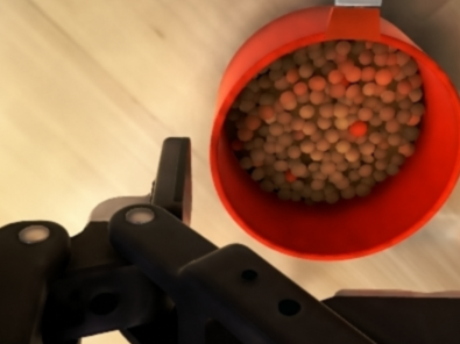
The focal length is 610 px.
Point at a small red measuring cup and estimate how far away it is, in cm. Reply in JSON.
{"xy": [301, 180], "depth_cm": 21.0}
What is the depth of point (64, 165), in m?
0.21
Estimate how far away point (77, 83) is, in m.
0.20
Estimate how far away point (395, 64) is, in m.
0.19
